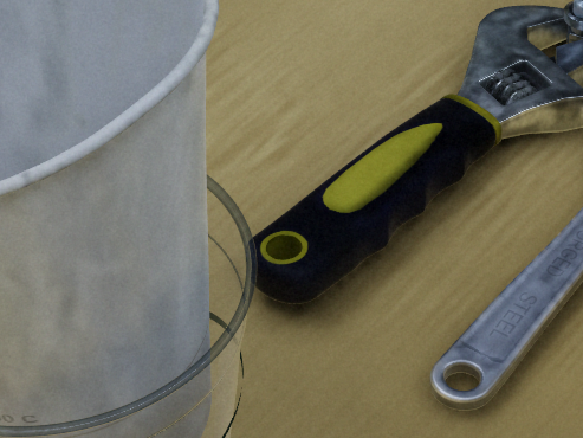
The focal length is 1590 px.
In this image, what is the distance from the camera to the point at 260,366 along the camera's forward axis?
1.528 ft

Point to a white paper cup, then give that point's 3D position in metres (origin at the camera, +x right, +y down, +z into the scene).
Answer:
(67,256), at (-0.041, 0.007, 0.290)

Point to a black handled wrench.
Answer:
(370,192)

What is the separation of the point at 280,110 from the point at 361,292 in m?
0.09

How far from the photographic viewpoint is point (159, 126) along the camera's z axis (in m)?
0.29

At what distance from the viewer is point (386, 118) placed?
0.54 meters

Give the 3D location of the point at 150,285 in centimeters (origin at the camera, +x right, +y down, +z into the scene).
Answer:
(-2.8, 1.3, 31.1)

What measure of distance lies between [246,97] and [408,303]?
11.4 cm

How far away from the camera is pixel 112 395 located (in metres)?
0.32

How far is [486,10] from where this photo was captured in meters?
0.59

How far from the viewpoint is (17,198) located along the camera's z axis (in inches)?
10.74

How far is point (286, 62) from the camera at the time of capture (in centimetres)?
57.1

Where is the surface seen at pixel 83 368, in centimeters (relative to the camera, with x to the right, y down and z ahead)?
(-4.1, 3.0, 31.3)

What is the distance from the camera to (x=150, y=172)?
0.962 ft

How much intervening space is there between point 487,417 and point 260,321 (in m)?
0.07
